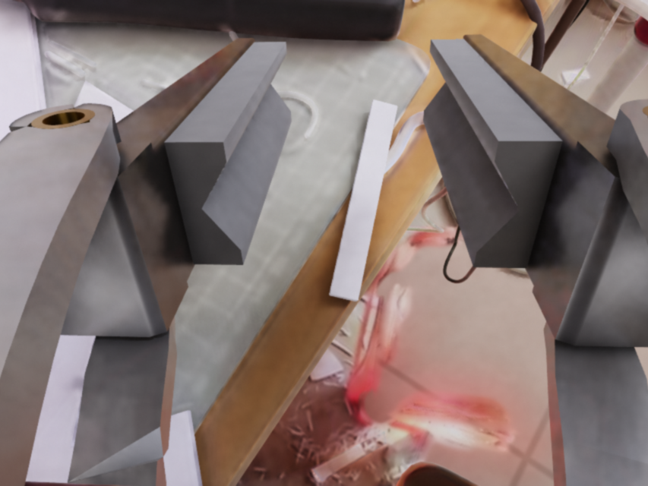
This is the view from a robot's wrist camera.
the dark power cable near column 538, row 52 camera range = 17.3 cm
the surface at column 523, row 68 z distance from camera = 7.8 cm
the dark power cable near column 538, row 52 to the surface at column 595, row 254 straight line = 15.4 cm
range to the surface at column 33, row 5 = 16.9 cm
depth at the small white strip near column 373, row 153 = 14.5 cm
